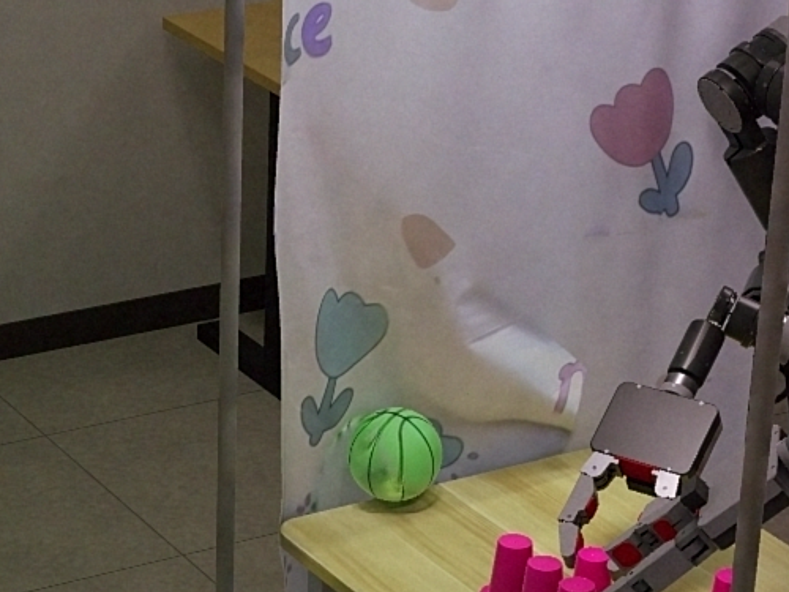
Q: I need the width of the green ball.
A: 0.13 m
